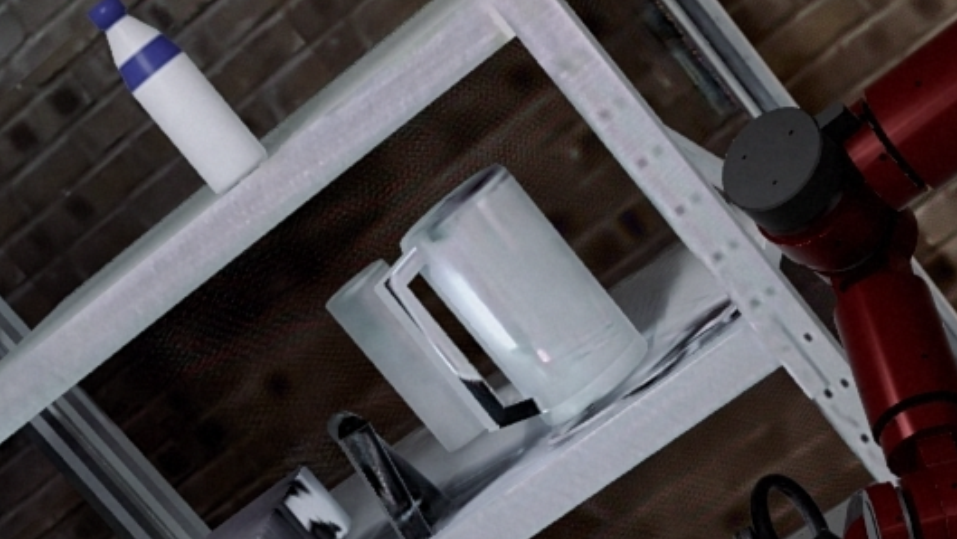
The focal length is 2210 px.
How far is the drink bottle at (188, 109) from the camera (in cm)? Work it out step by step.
Physical span ~ 22.4 cm
Edges: (99, 2), (243, 175)
Span in pixels = sqrt((243 - 99)**2 + (175 - 2)**2) = 225 px
Depth = focal length * physical span / span in pixels = 2210 * 22.4 / 225 = 220.0 cm
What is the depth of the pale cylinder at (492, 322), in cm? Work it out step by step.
Physical span ~ 19.3 cm
Edges: (437, 367), (576, 255)
Span in pixels = sqrt((576 - 437)**2 + (367 - 255)**2) = 179 px
Depth = focal length * physical span / span in pixels = 2210 * 19.3 / 179 = 238.3 cm
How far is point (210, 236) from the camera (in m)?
2.274
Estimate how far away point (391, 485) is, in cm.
238.1
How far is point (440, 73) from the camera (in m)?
2.168
